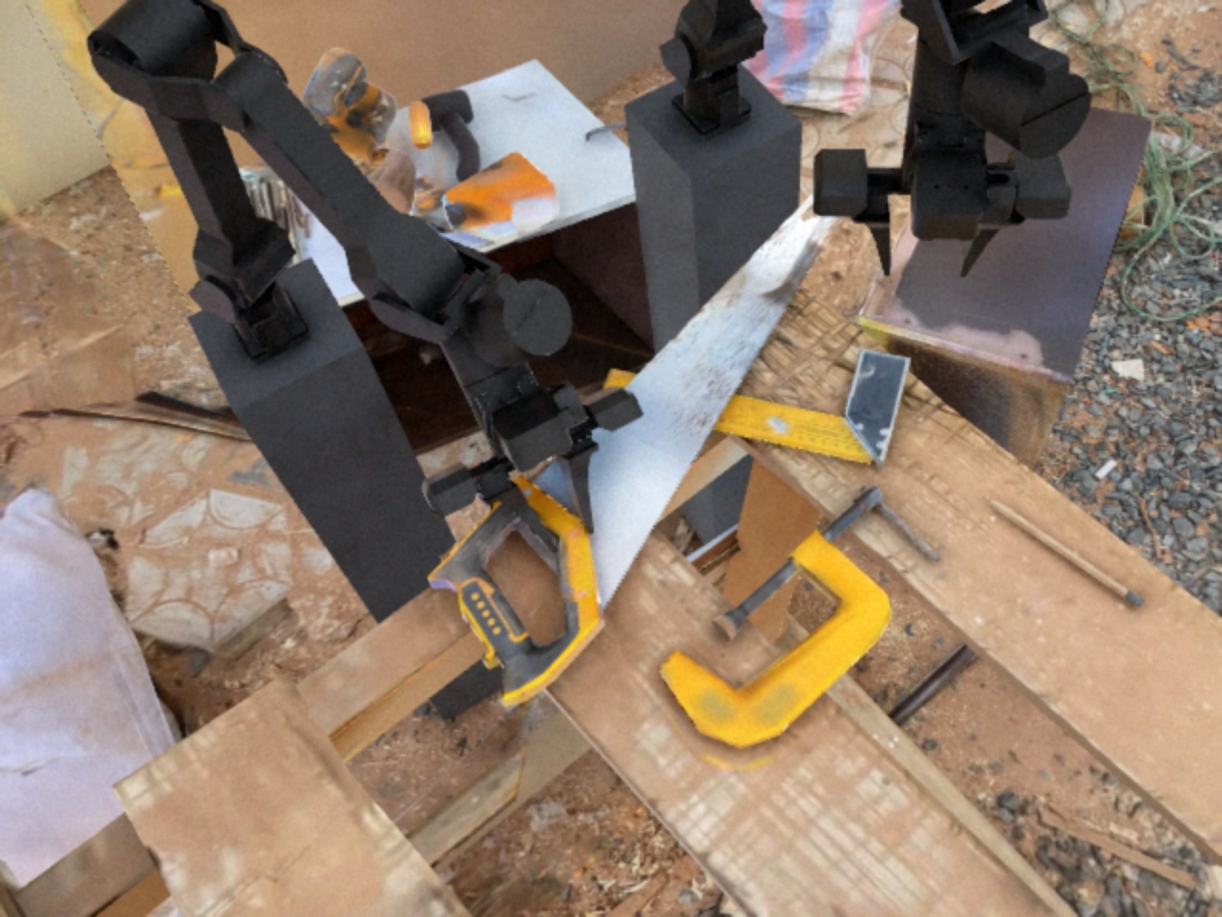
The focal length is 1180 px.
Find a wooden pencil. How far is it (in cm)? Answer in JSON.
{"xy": [1112, 585], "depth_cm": 93.9}
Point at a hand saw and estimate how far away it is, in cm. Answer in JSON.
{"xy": [592, 570], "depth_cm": 96.4}
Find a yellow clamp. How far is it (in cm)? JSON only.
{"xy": [825, 663], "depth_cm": 92.2}
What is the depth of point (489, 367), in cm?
92.5
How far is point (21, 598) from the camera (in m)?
1.61
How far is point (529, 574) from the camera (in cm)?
100.4
